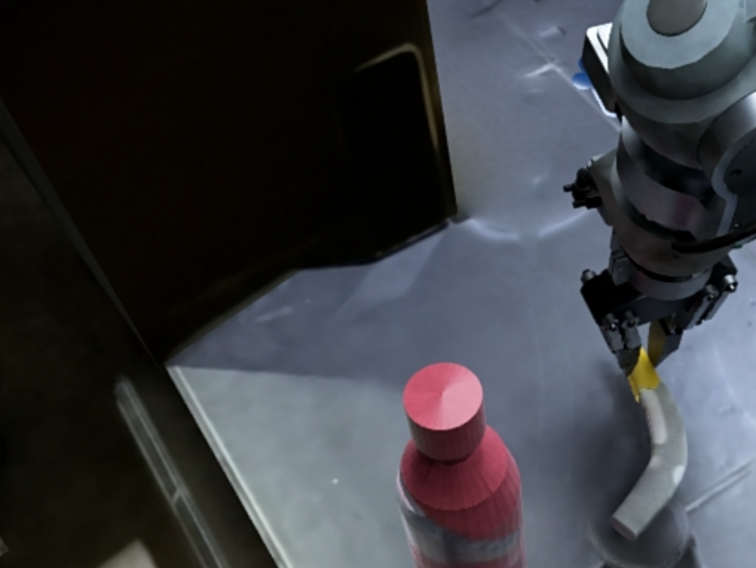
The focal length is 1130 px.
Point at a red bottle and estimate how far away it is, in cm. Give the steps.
Location: (467, 552)
Endpoints: (407, 538), (522, 518)
Apparent span = sqrt((522 - 407)**2 + (538 - 518)**2) = 117 px
Physical span ~ 6.5 cm
Depth = focal length * physical span / apparent span = 1130 * 6.5 / 117 = 62.8 cm
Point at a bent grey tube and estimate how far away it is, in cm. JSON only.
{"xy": [658, 492], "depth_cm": 70.7}
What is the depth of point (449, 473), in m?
0.570
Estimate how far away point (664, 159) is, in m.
0.541
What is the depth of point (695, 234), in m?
0.546
